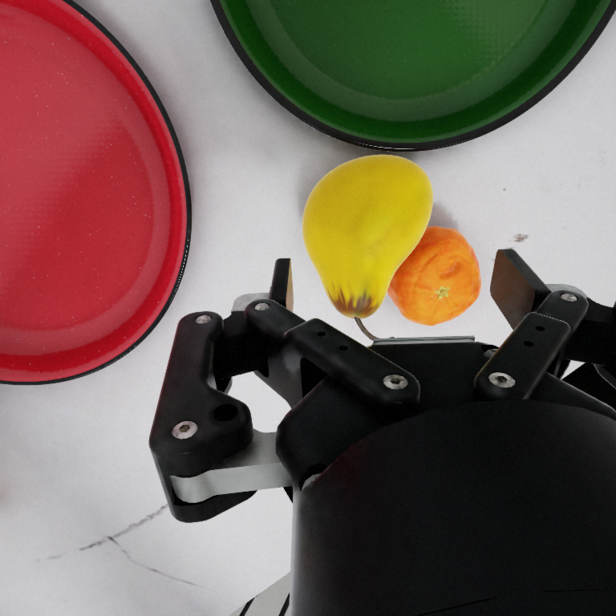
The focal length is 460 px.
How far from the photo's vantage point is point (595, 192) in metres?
0.296

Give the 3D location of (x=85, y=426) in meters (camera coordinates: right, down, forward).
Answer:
(-0.174, 0.093, 0.360)

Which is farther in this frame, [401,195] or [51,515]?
[51,515]

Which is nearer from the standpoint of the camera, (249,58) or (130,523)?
(249,58)

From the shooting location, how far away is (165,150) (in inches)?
10.82

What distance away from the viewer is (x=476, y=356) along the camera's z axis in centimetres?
12.8

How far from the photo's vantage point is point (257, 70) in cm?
25.1

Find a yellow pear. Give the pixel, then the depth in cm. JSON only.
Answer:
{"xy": [362, 234], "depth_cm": 23.5}

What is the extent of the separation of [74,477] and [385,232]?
32.4cm

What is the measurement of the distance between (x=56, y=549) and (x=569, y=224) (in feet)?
1.588

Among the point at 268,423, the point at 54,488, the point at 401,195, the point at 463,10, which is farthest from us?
the point at 54,488

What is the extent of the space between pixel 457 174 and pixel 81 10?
0.763 ft

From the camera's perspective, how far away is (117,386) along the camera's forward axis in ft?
1.142

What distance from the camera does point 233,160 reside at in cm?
29.3

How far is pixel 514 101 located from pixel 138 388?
315mm

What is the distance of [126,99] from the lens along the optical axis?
0.277 meters

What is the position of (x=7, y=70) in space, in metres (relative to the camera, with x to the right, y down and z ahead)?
(-0.178, -0.141, 0.273)

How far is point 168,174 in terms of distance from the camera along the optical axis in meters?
0.287
